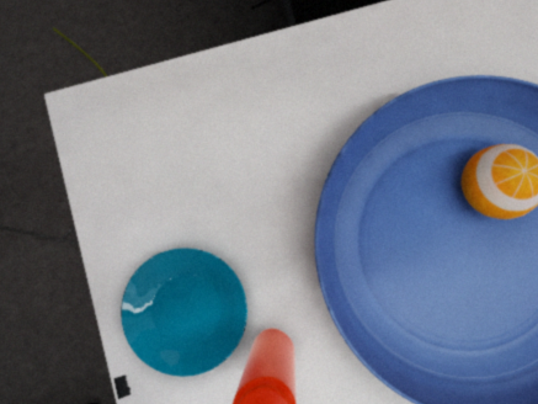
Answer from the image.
### will need to grip the small teal toy plate near 174,303, how wide is it
a: 61mm
b: 99mm
b

### Which one is closer up, the orange fruit near 510,192 or the red squeeze bottle?
a: the red squeeze bottle
b: the orange fruit
a

### Please estimate how far the orange fruit near 510,192 lies from the small teal toy plate near 174,303.
a: 265mm
b: 476mm
a

